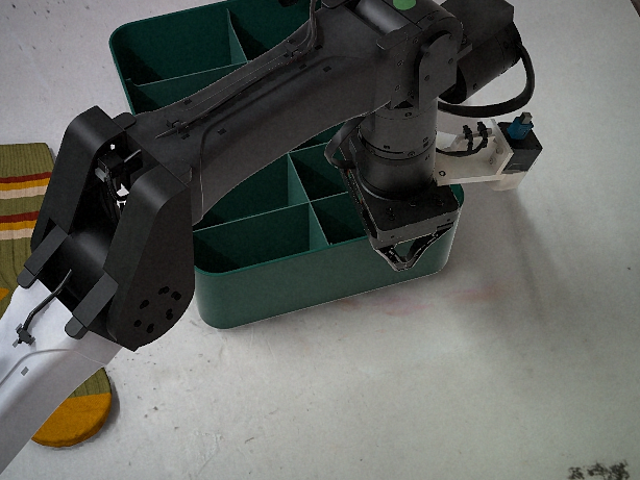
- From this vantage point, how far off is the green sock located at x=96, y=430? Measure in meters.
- about 1.18 m
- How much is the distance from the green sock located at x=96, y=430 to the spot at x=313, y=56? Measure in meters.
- about 0.38 m
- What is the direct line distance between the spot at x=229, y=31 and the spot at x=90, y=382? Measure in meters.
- about 0.37 m
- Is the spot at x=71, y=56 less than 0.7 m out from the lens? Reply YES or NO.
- NO
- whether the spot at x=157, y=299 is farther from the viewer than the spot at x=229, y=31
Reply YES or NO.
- NO
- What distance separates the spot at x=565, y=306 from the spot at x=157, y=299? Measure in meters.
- about 0.45 m
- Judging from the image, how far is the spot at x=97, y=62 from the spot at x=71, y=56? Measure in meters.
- about 0.03 m
